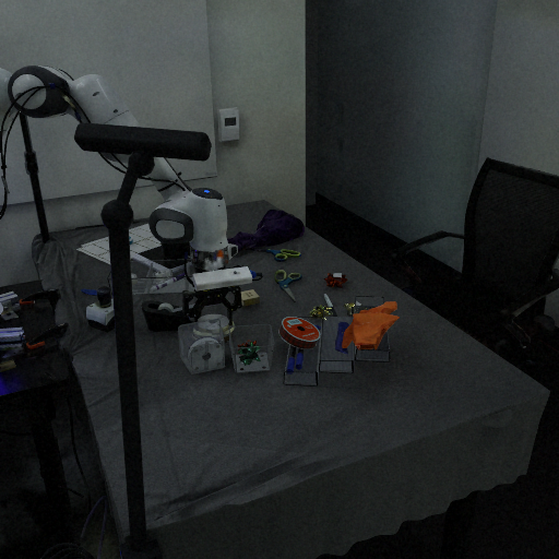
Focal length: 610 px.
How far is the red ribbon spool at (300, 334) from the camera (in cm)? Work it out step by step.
Actual size ≈ 9.5 cm
Edges: (280, 325), (317, 341)
Size in the image = √((317 − 280)² + (341 − 325)²) = 40 px
Depth = focal length × actual size ÷ size in the image = 610 × 9.5 ÷ 40 = 144.9 cm
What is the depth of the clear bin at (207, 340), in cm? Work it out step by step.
Actual size ≈ 11.4 cm
Edges: (197, 322), (207, 370)
Size in the image = √((207 − 197)² + (370 − 322)²) = 49 px
Depth = focal length × actual size ÷ size in the image = 610 × 11.4 ÷ 49 = 141.9 cm
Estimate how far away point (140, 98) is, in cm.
219.2
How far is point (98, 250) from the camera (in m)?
2.065
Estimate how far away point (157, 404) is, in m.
1.288
